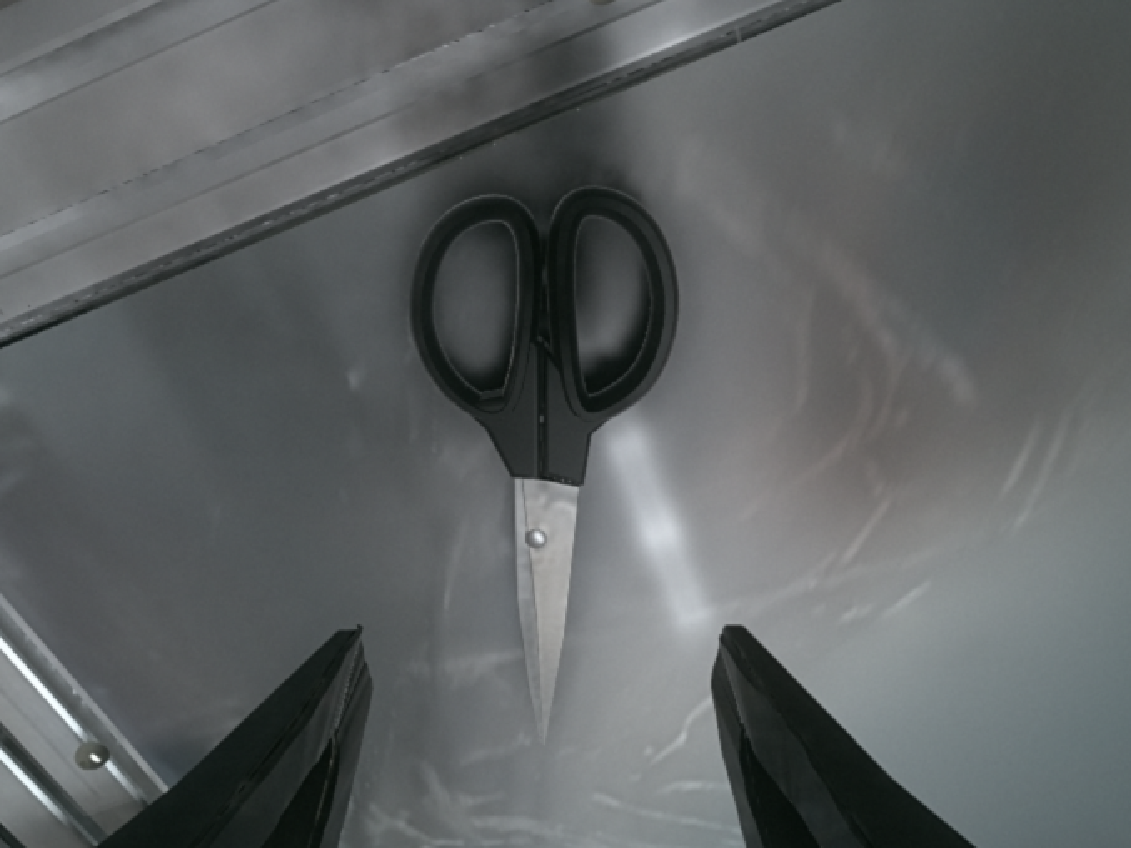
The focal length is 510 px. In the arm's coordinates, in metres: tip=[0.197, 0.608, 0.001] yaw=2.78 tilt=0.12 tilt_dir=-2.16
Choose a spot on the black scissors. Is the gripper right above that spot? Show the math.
Black scissors: at (547, 575)
Spot straight below the gripper: (539, 496)
Gap right in the picture: about 0.002 m
Gap up in the picture: about -0.027 m
Picture right, in the arm's axes = (cos(yaw), sin(yaw)) = (cos(2.78), sin(2.78)) = (-0.935, 0.354)
Picture up, in the arm's axes = (-sin(yaw), cos(yaw)) = (-0.354, -0.935)
Move = gap right * picture right + gap up * picture up = 0.002 * (-0.935, 0.354) + (-0.027) * (-0.354, -0.935) = (0.008, 0.026) m
Target = tip + move = (0.197, 0.608) + (0.008, 0.026) = (0.205, 0.634) m
Distance to move = sqrt(0.008^2 + 0.026^2) = 0.027 m
Lined up (within 0.02 m)? 0.027 >= 0.02, so no
